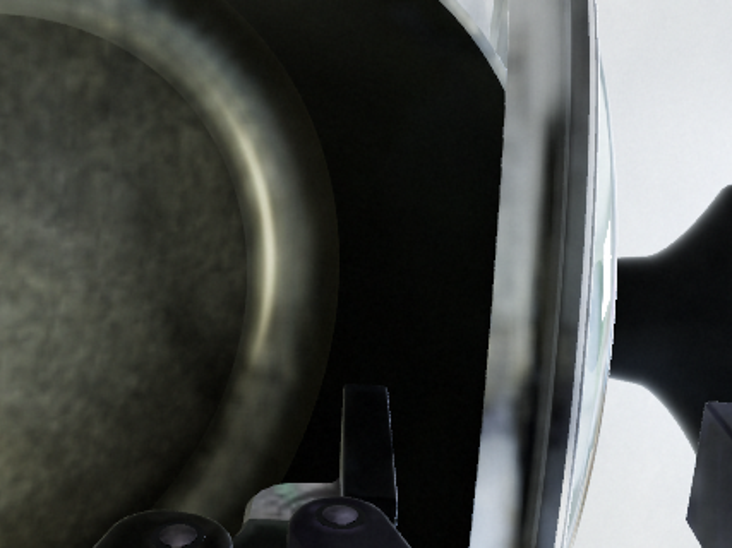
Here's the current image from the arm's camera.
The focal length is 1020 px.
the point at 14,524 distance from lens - 8.5 inches.
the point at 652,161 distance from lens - 15.1 inches.
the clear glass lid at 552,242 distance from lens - 6.2 inches.
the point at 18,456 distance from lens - 8.3 inches.
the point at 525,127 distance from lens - 6.4 inches.
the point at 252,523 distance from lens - 5.0 inches.
